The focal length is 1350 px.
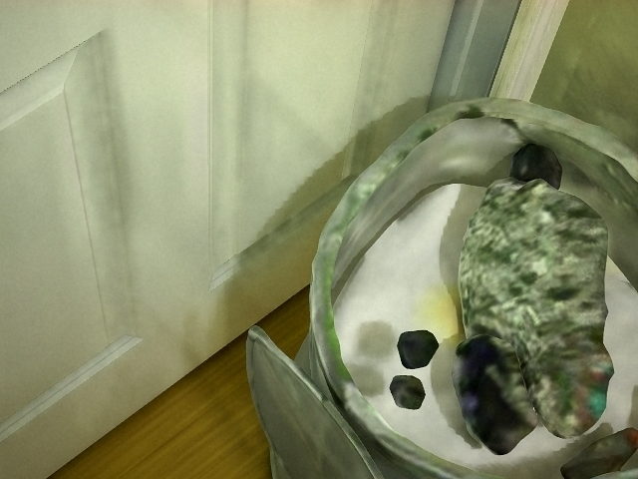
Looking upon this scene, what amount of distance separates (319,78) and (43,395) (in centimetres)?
48.7

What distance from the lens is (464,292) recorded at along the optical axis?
1.470 m

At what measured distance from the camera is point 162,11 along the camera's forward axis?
1.077 meters

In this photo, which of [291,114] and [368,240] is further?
[368,240]

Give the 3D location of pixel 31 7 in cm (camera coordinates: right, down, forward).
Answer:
(-20.3, -16.3, 95.2)

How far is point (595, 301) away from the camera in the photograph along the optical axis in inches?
55.05

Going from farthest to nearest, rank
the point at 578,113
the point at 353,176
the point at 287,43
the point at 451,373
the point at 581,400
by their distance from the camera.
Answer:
the point at 353,176 > the point at 578,113 > the point at 451,373 > the point at 581,400 > the point at 287,43

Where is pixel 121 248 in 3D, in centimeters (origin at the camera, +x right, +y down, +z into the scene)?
(-20.1, 1.0, 137.3)

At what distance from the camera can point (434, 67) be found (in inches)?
62.17

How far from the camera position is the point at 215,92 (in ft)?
4.159

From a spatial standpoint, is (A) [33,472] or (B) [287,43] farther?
(A) [33,472]

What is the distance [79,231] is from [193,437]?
0.573m

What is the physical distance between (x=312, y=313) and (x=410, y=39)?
331 millimetres

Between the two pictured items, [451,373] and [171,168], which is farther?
[451,373]

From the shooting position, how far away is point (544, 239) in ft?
4.697

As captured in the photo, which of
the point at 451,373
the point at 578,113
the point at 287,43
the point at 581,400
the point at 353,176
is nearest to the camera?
the point at 287,43

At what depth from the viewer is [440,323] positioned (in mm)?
1487

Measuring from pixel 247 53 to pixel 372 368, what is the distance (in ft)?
1.360

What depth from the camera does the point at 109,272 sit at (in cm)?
140.5

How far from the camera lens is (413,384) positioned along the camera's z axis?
4.406 ft

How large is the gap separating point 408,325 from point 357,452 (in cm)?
24.2

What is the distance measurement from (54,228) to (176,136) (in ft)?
0.463

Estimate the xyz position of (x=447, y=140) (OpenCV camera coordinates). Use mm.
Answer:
(144, -112, 1524)
